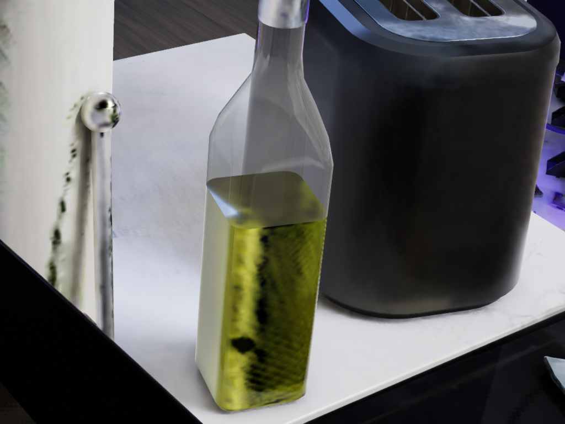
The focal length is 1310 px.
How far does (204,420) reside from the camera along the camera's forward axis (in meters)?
0.759

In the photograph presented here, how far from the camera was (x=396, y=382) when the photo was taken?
0.812m

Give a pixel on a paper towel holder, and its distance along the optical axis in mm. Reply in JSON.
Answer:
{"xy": [105, 116], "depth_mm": 592}

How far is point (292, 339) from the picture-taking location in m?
0.751

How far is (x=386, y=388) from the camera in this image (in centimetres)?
80.1

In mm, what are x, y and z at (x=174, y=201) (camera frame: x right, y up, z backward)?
(-80, 8, -971)

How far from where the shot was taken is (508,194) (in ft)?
2.744

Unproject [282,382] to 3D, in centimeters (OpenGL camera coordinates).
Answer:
(0.0, -10.0, -76.5)

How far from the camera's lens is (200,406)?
769mm

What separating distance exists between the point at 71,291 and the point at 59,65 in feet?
0.402

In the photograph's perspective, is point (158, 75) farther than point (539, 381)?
Yes

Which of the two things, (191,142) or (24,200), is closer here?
(24,200)

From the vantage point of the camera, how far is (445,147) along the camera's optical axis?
2.621ft

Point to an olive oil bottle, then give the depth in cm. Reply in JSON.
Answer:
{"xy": [255, 167], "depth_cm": 68.2}

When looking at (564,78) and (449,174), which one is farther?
(564,78)

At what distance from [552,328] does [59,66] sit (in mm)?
430

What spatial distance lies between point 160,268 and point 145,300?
4.0 centimetres

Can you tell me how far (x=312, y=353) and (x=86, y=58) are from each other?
305 millimetres

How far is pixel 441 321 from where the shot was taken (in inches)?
34.09
